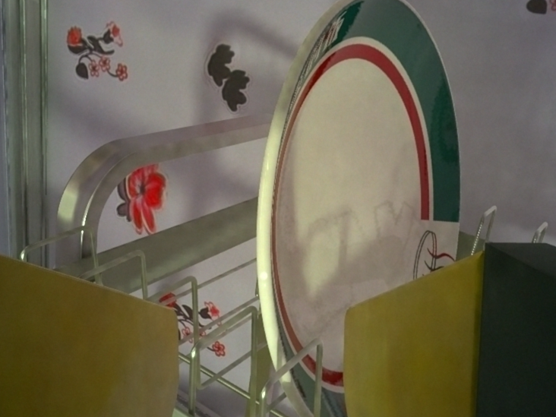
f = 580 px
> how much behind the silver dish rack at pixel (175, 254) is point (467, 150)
Approximately 5.9 inches.
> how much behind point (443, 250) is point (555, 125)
Approximately 3.6 inches.
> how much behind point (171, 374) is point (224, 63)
Approximately 20.3 inches.
